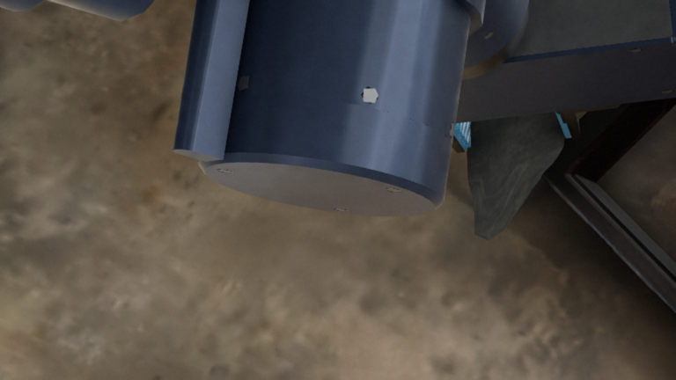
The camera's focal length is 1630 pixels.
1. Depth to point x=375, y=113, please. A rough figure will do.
Approximately 40 centimetres
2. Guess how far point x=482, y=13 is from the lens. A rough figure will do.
Approximately 44 centimetres
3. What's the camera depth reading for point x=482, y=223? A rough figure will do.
Approximately 74 centimetres
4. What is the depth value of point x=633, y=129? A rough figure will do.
Approximately 79 centimetres
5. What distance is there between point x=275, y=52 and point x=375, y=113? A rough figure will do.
Approximately 3 centimetres
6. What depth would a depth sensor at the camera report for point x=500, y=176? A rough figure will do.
Approximately 74 centimetres
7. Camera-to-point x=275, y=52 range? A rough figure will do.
Approximately 41 centimetres
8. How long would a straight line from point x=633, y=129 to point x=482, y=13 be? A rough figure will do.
Approximately 37 centimetres
